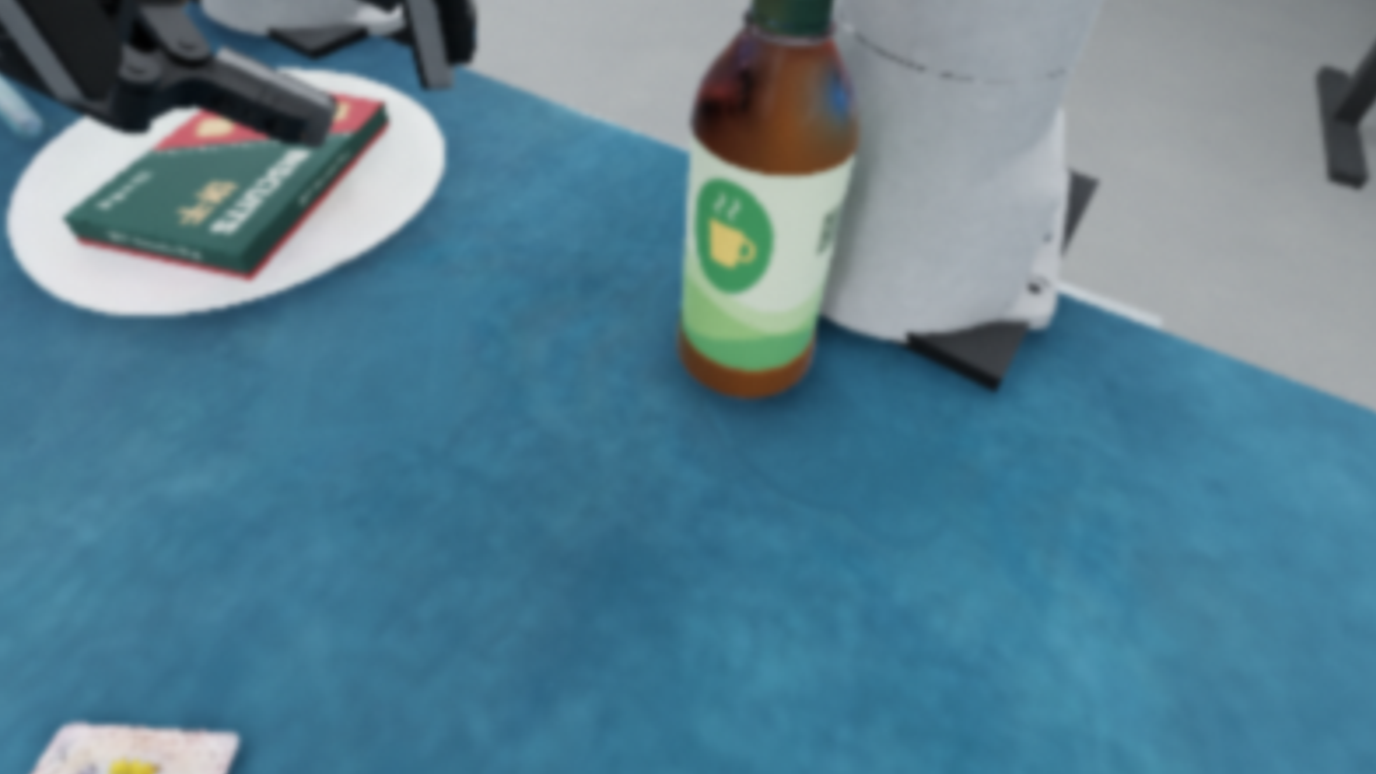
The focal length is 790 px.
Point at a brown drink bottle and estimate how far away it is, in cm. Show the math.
Location: (765, 197)
Edges: (690, 194), (839, 218)
Span in pixels = √((839 − 690)² + (218 − 194)²) = 151 px
Physical span ≈ 6.0 cm
Distance from the camera = focal length × physical span / span in pixels = 790 × 6.0 / 151 = 31.4 cm
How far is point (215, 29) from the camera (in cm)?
57.2
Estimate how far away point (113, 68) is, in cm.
18.3
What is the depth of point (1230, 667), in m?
0.306
